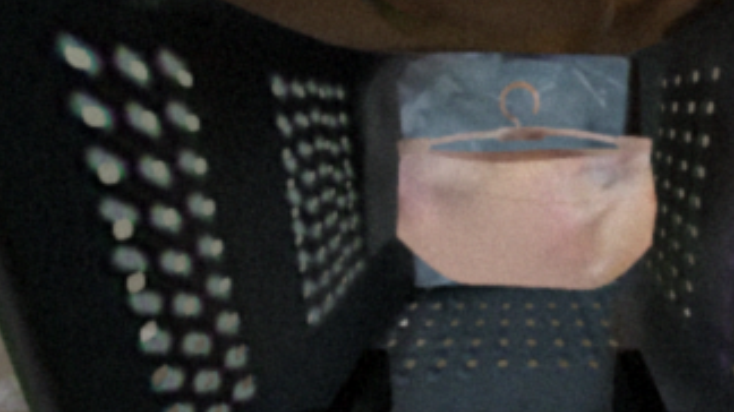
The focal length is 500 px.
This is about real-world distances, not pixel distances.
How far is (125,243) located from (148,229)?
18 mm

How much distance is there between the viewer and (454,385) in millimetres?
458

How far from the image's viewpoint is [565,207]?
50.6 cm

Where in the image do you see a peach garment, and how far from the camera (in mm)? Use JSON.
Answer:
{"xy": [456, 227], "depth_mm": 588}

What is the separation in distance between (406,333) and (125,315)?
30.3 centimetres

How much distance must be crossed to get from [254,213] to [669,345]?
41.1cm

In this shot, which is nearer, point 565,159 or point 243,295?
point 243,295

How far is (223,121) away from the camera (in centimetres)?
41.2

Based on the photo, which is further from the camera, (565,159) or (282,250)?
(565,159)

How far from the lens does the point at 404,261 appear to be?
28.68 inches

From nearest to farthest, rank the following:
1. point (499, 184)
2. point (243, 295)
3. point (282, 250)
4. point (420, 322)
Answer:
point (243, 295)
point (282, 250)
point (499, 184)
point (420, 322)

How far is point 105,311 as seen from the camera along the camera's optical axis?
0.32 meters

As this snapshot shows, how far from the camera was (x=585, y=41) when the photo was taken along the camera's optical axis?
0.944 feet

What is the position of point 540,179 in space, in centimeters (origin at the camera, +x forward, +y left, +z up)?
(51.5, -19.3, 2.7)

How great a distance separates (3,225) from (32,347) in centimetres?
5.8

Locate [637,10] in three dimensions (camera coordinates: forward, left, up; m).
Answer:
(0.210, -0.124, 0.089)

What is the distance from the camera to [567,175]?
505 millimetres

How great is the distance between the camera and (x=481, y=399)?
43.3 centimetres
